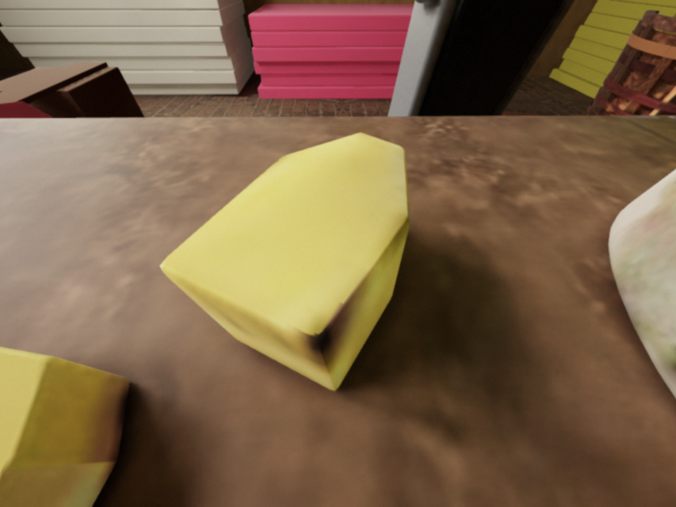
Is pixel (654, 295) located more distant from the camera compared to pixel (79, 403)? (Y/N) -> Y
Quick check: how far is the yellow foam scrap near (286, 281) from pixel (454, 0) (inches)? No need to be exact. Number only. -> 20
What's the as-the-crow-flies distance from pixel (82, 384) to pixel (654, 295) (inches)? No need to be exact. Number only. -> 8
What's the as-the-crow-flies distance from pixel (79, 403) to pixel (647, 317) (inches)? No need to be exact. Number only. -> 7
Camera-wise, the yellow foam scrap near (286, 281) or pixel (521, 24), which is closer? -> yellow foam scrap near (286, 281)
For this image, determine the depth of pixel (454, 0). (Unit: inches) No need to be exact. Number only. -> 14
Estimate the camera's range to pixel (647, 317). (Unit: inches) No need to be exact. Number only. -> 4
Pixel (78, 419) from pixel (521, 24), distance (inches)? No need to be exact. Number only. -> 24
